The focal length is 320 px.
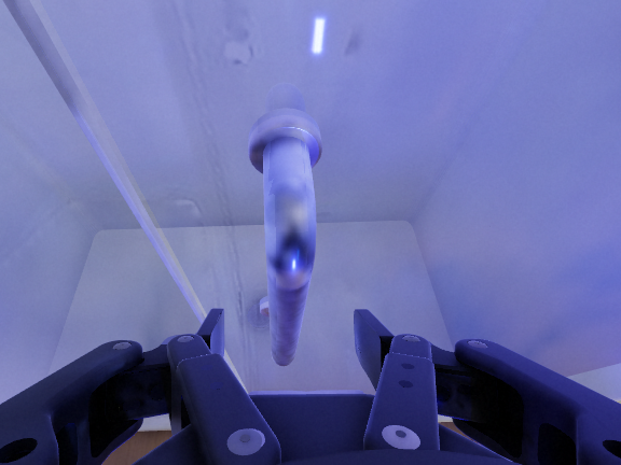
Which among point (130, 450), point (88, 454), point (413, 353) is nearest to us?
point (88, 454)

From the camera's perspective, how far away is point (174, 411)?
8.7 centimetres

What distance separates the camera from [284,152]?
132 millimetres

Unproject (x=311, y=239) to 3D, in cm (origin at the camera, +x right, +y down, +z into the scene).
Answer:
(-0.1, 0.2, 12.6)

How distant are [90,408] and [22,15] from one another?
4.72 inches

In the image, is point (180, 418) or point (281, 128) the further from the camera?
point (281, 128)

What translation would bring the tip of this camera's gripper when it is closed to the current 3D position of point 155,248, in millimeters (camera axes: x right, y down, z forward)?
(-92, -35, 46)

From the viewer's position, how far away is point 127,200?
0.16m

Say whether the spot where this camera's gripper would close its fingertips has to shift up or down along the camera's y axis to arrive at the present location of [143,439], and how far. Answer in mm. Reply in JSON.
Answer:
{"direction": "down", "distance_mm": 642}

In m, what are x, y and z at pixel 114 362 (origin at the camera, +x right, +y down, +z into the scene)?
(-0.055, 0.036, 0.084)

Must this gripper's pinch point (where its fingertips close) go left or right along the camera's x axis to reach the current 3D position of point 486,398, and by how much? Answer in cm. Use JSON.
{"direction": "right", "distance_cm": 6.2}

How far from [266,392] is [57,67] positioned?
0.13m

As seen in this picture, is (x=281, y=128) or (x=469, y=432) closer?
(x=469, y=432)

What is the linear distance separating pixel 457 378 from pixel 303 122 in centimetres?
10.7

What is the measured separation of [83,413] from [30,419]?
1.7cm

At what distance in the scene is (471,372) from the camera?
0.10 metres

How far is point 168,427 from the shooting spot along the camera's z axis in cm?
100.9

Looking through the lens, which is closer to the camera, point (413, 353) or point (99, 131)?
point (413, 353)

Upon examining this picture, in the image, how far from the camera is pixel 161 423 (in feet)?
3.31

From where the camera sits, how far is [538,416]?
3.32 inches

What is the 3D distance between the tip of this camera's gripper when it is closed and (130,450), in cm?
121.3

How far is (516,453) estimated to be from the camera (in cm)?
9.3

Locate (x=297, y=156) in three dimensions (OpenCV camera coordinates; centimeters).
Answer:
(-0.7, -3.1, 13.2)

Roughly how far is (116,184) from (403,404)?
0.507 ft

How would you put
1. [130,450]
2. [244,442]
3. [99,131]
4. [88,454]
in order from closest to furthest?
1. [244,442]
2. [88,454]
3. [99,131]
4. [130,450]

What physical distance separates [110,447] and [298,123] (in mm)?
127

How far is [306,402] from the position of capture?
7.5 centimetres
